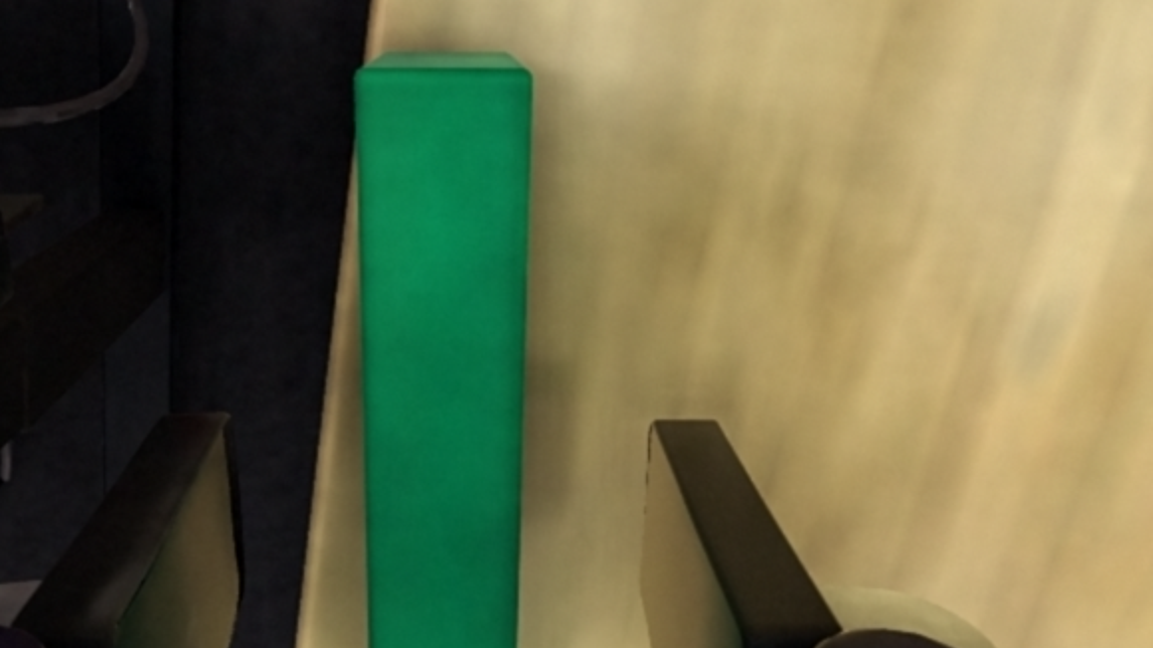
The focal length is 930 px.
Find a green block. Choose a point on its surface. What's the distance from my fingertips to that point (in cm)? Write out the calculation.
Where the fingertips would meet: pixel (441, 496), depth ≈ 10.2 cm
Green block: pixel (460, 239), depth ≈ 8.0 cm
Ahead = object depth - fingertip depth = 8.0 - 10.2 = -2.2 cm
Right of the fingertips ≈ 0.2 cm
Down from the fingertips ≈ -2.7 cm
Straight-line distance = sqrt(ahead^2 + right^2 + down^2) = sqrt((-2.2)^2 + 0.2^2 + (-2.7)^2) = 3.5 cm
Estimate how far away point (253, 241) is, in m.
0.959
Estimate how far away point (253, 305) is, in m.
0.978
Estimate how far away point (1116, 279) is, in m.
0.111
